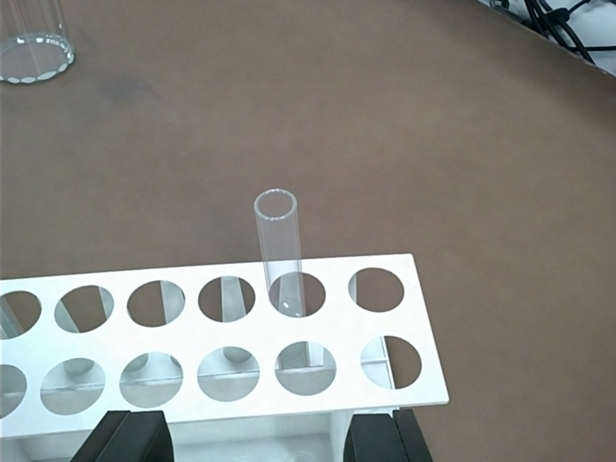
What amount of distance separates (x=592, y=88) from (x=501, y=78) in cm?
6.9

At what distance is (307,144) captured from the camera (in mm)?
485

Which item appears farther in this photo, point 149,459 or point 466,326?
point 466,326

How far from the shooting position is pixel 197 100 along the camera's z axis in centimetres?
51.8

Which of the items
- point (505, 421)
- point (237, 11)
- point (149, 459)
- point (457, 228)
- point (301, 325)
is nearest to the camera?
point (149, 459)

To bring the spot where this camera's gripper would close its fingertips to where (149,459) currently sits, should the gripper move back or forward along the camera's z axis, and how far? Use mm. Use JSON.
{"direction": "back", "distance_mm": 28}

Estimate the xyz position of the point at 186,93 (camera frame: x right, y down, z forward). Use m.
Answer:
(-0.094, -0.107, 0.524)

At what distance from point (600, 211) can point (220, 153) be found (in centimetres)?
26.0

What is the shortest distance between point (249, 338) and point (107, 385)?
0.179 ft

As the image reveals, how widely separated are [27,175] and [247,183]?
0.493 ft

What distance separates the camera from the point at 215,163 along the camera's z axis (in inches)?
18.51

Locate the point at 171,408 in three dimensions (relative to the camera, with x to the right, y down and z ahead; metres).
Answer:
(-0.049, 0.063, 0.241)

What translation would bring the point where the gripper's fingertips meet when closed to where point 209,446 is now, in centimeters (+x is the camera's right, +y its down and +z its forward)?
(-3.6, 5.2, 15.7)

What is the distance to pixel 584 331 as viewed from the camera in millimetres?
380

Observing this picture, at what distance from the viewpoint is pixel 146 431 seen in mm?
153

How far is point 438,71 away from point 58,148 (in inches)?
11.80

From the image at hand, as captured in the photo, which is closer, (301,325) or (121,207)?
(301,325)

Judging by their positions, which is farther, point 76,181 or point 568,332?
point 76,181

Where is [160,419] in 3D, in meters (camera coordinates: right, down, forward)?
(-0.035, 0.045, 0.159)

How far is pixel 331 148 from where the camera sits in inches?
18.98

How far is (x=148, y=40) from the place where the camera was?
1.880 feet

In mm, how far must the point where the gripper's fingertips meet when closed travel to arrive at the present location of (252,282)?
113

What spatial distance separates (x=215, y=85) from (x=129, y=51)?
88mm

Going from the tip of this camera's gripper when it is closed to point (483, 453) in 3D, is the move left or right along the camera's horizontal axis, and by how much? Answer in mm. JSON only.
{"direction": "right", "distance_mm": 98}

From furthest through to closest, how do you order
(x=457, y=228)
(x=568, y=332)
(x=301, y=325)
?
(x=457, y=228), (x=568, y=332), (x=301, y=325)

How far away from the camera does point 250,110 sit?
0.510 metres

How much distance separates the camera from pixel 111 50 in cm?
56.2
